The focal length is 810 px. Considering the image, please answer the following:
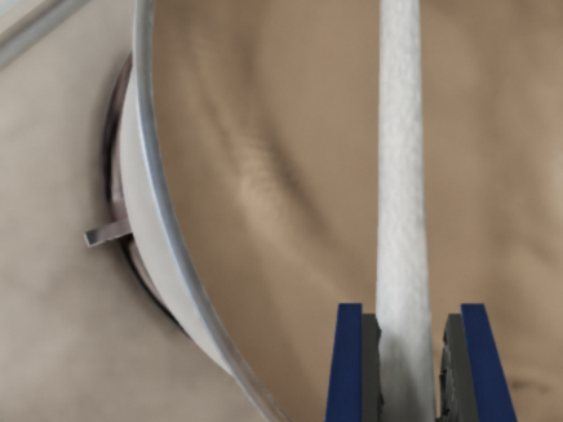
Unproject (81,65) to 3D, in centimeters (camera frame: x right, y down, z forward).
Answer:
(-9.2, -6.8, 38.6)

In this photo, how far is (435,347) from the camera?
0.801 ft

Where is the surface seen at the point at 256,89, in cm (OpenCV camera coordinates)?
(-0.7, -3.5, 23.5)

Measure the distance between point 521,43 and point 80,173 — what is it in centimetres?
20.9

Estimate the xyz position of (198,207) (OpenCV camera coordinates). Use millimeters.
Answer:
(-22, -1, 225)

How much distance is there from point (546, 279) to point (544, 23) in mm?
88

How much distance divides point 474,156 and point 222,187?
3.36 inches

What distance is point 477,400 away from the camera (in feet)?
0.35

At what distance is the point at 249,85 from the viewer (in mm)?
235

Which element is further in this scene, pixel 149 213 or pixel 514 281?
pixel 514 281

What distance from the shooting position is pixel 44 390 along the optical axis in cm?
36.7

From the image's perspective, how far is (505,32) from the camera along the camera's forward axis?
0.27 meters

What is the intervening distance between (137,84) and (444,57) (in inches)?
4.63

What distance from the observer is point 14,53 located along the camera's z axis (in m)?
0.38

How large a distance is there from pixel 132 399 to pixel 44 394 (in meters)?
0.04

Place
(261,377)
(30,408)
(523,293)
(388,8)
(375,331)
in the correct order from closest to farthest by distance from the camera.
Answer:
(375,331), (388,8), (261,377), (523,293), (30,408)

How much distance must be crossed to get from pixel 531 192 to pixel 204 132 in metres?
0.11

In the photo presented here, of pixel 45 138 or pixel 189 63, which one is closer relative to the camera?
pixel 189 63

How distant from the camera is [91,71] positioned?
38.7cm

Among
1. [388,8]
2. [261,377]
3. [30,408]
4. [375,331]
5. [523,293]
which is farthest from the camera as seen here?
[30,408]

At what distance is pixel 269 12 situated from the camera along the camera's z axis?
0.24 m

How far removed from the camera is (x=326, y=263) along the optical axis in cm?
23.6

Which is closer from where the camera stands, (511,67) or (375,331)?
(375,331)
